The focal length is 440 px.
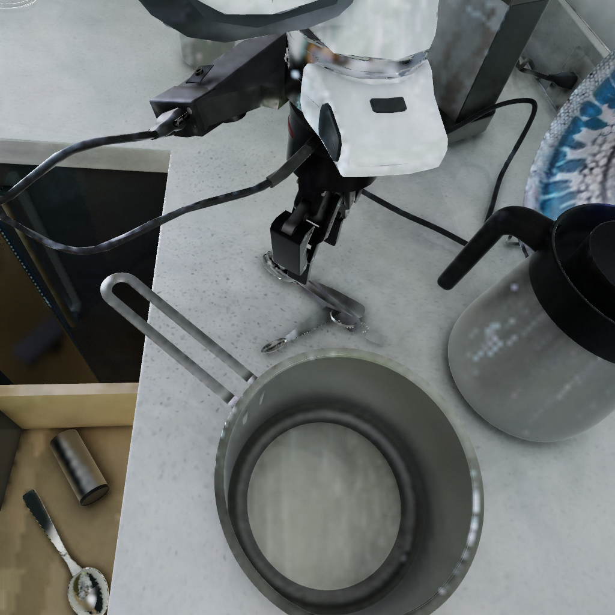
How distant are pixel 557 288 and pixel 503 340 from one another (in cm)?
7.1

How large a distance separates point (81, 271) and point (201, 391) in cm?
50.4

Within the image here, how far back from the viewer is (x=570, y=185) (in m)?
0.549

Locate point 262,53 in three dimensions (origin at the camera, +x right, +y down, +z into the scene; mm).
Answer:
(-32, -178, 311)

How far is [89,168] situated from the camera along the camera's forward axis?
0.605 metres

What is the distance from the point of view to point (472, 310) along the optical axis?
42.4 centimetres

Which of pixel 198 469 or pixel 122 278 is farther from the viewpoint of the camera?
pixel 198 469

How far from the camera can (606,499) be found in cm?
40.2

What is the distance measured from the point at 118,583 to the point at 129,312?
0.635ft

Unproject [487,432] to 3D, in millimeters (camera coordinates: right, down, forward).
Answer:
(171, 118, 422)

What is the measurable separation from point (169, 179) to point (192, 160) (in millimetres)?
46

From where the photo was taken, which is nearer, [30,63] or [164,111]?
[164,111]

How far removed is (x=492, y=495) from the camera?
1.277 feet

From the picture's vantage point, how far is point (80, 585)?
0.449 m

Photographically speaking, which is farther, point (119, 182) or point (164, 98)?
point (119, 182)

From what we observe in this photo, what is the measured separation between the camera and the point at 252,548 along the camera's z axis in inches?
13.26

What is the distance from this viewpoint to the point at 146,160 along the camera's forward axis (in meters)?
0.586
